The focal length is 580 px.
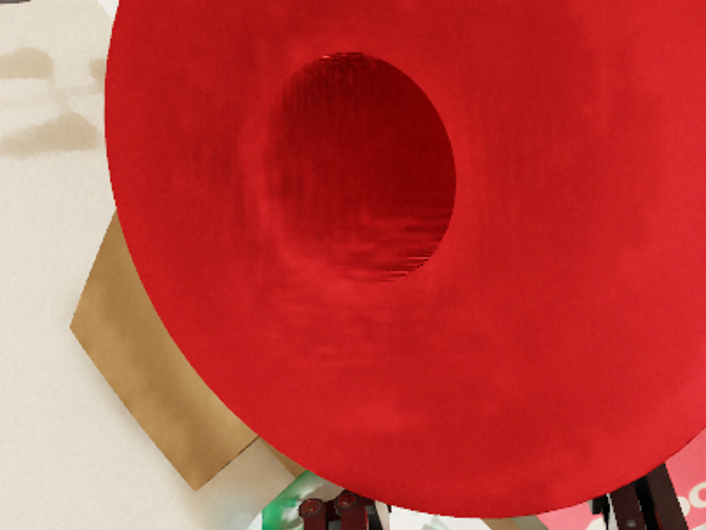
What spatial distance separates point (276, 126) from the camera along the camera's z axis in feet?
0.424

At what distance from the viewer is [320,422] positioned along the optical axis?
14.3 centimetres

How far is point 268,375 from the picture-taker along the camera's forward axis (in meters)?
0.148

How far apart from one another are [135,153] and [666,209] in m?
0.131

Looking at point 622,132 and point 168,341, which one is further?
point 168,341

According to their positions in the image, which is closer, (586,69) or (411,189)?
(586,69)

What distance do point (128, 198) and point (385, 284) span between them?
85 mm

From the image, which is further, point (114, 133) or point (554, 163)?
point (114, 133)

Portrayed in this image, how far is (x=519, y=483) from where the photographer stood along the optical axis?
0.116 meters

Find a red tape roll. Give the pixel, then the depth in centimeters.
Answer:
(453, 221), 10.5 centimeters

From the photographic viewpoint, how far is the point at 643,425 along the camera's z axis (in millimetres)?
97

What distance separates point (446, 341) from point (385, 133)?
81mm

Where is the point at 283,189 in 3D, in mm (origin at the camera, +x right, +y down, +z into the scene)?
(-16, -18, 136)

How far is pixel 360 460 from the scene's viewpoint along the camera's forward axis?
14.1 centimetres

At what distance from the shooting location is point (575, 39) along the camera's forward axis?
8.3cm

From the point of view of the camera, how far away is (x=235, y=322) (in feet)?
0.487

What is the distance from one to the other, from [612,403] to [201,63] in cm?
11.4

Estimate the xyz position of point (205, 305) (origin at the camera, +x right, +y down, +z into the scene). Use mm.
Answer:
(-40, 11, 153)
